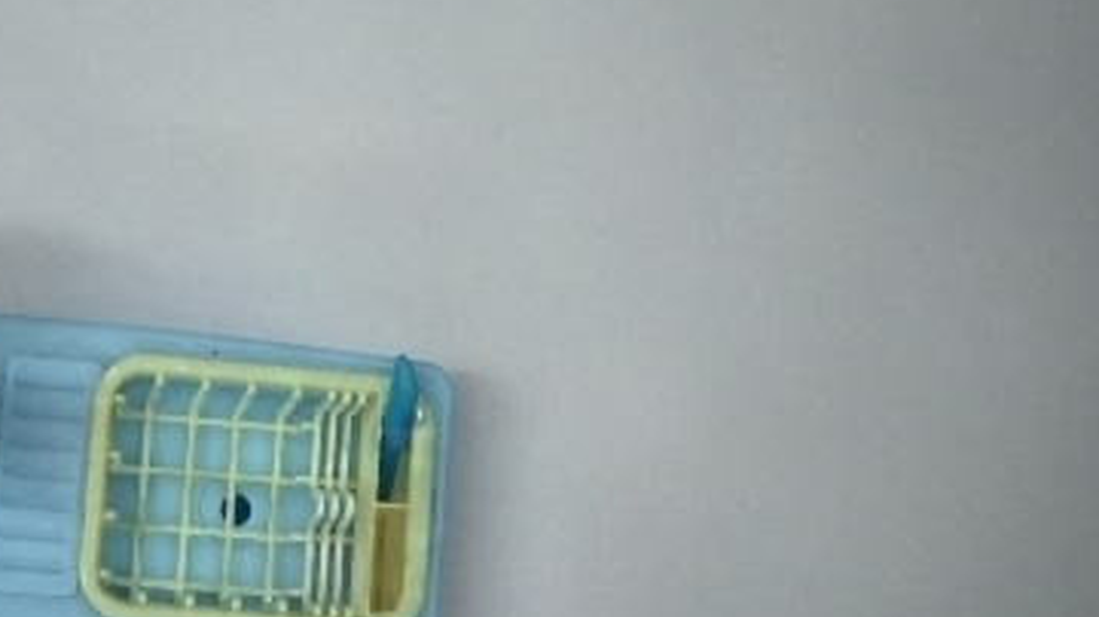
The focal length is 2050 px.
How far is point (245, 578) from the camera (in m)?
1.140
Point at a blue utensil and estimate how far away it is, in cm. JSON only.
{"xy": [395, 410], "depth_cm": 110.6}
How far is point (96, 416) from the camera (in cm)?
107.7
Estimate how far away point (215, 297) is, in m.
1.213
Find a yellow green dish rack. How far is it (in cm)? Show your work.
Location: (373, 594)
Opposite edges: (86, 485), (430, 508)
Span in pixels = √((430 - 86)² + (508 - 485)²) = 345 px
Real span ≈ 18.4 cm
Depth = focal length · real span / span in pixels = 2050 · 18.4 / 345 = 109.3 cm
